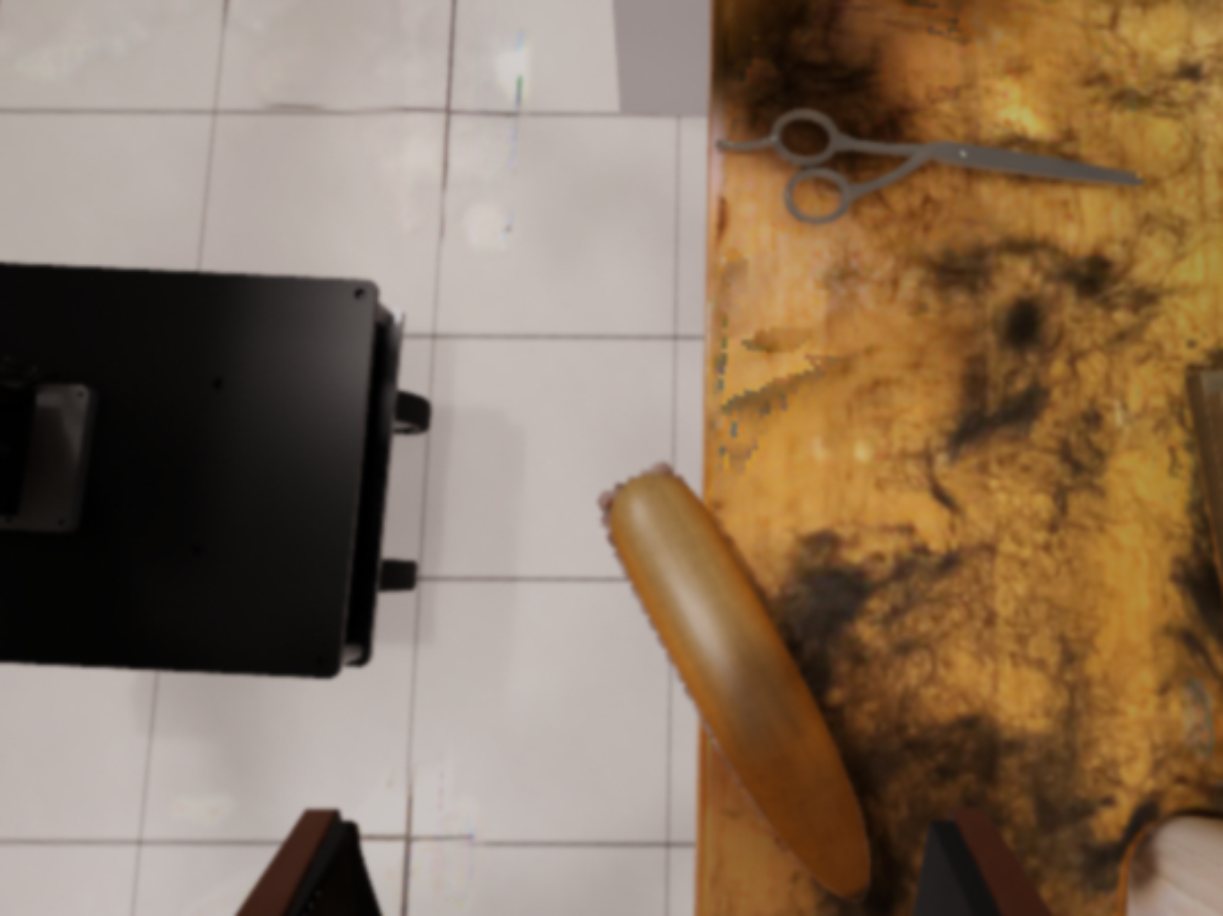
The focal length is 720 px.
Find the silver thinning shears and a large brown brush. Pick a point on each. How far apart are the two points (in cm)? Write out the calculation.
Silver thinning shears: at (1074, 173), depth ≈ 27.7 cm
Large brown brush: at (772, 693), depth ≈ 21.3 cm
Offset across the image ≈ 22.1 cm
Depth offset = 27.7 - 21.3 = 6.4 cm
Distance = √(offset across the image² + depth offset²) = √(22.1² + 6.4²) = 23.0 cm
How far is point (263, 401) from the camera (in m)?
0.845
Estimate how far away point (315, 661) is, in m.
0.808
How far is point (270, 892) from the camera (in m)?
0.080
